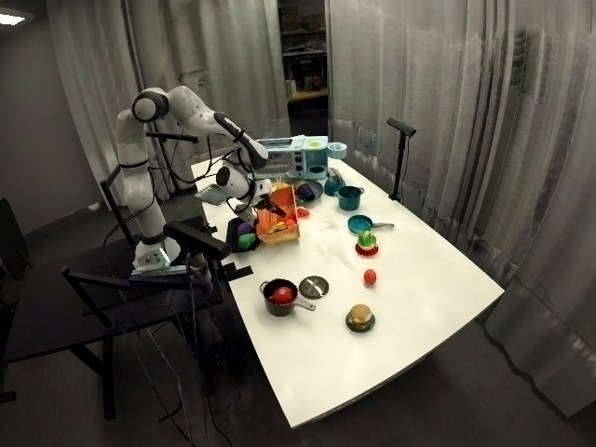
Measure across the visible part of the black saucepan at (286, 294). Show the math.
Real span ≈ 12.1 cm
Edges: (283, 279), (290, 313)
Span in the image = sqrt((290 - 283)^2 + (313 - 279)^2) = 35 px
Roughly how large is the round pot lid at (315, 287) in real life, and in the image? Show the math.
Real span ≈ 10.8 cm
Edges: (299, 287), (328, 287)
Span in the image = 328 - 299 = 29 px
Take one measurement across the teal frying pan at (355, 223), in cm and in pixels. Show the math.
Real span ≈ 21.3 cm
Edges: (347, 224), (393, 224)
Span in the image = 393 - 347 = 46 px
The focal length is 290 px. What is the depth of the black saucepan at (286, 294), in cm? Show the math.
Distance from the camera = focal length * real span / span in the image = 290 * 12.1 / 35 = 100.3 cm
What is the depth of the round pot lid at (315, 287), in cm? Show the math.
Distance from the camera = focal length * real span / span in the image = 290 * 10.8 / 29 = 108.0 cm
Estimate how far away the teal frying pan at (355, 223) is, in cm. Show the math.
Distance from the camera = focal length * real span / span in the image = 290 * 21.3 / 46 = 134.3 cm
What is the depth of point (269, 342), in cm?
88.7
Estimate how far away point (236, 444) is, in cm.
118.6
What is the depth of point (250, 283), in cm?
109.4
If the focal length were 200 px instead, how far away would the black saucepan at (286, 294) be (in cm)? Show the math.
Distance from the camera = focal length * real span / span in the image = 200 * 12.1 / 35 = 69.1 cm
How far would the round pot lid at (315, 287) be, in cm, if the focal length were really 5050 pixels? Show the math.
Distance from the camera = focal length * real span / span in the image = 5050 * 10.8 / 29 = 1880.7 cm
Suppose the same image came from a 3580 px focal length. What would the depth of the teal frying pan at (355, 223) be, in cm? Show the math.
Distance from the camera = focal length * real span / span in the image = 3580 * 21.3 / 46 = 1657.7 cm
